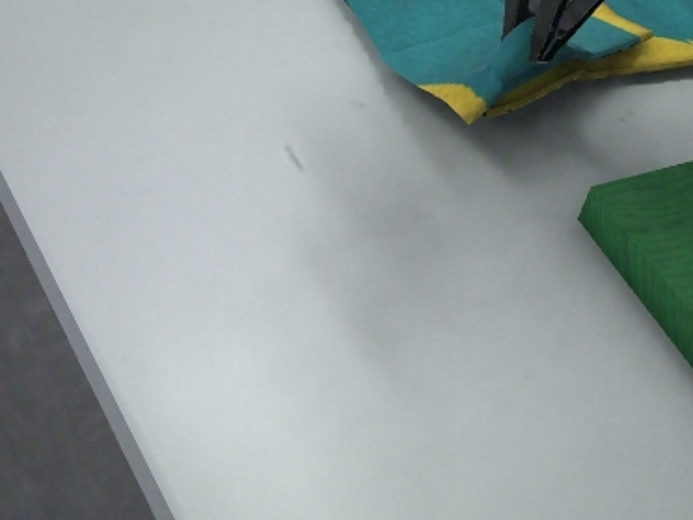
Estimate how far the spot at pixel (494,196) lies from the spot at pixel (312,56) in the physical scene.
A. 4.6 inches
B. 8.1 inches
C. 2.6 inches
A
So how far away from us is the spot at pixel (582,403) in this picture?
A. 28.4 inches
B. 15.8 inches
B
How far away from the viewer does the spot at pixel (312,56) sit?
A. 90.0 inches
B. 42.8 inches
C. 20.4 inches
D. 189.2 inches
C
How far off is the spot at pixel (494,196) from whoever took this picture?
A. 7.7 inches
B. 11.9 inches
C. 18.5 inches
C
Is the spot at pixel (528,86) nearer the camera than the spot at pixel (297,472) is?
A. Yes
B. No
B
Which of the spot at pixel (41,506) and the spot at pixel (688,146) is at the front, depth-wise?
A. the spot at pixel (688,146)
B. the spot at pixel (41,506)
A
